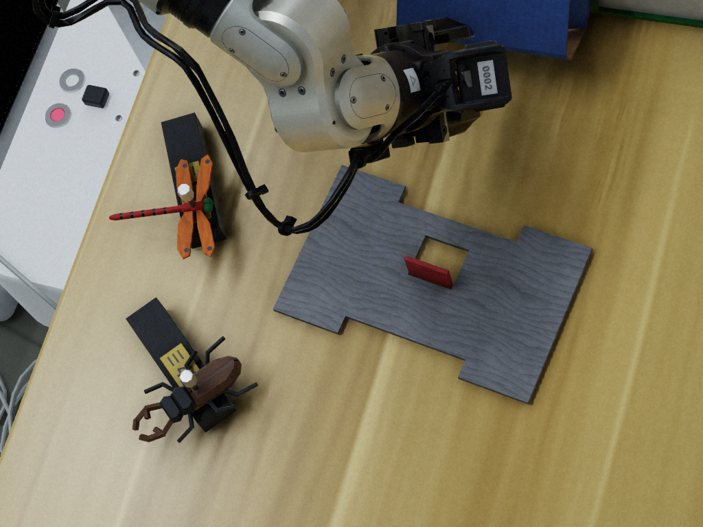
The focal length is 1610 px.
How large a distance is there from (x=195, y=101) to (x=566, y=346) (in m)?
0.339

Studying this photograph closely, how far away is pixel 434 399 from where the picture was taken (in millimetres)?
1080

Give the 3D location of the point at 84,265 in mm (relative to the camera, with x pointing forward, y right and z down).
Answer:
(1164, -193, 1)

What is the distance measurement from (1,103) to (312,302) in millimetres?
873

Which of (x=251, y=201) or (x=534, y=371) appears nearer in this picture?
(x=534, y=371)

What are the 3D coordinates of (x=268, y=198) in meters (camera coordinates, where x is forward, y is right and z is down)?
(1.160, -0.060, -0.047)

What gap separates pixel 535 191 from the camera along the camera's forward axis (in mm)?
1126

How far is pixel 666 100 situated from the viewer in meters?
1.137

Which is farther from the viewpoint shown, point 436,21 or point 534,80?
point 534,80

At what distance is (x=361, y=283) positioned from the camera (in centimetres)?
111.7

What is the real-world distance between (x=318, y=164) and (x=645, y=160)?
0.233m

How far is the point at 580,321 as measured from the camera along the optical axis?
1.084m

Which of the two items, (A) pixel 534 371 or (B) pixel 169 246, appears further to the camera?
(B) pixel 169 246

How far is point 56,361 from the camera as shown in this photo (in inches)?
44.77

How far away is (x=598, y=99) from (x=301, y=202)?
0.225m

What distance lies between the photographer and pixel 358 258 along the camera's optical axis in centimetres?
112.4

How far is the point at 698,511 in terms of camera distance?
1.021m
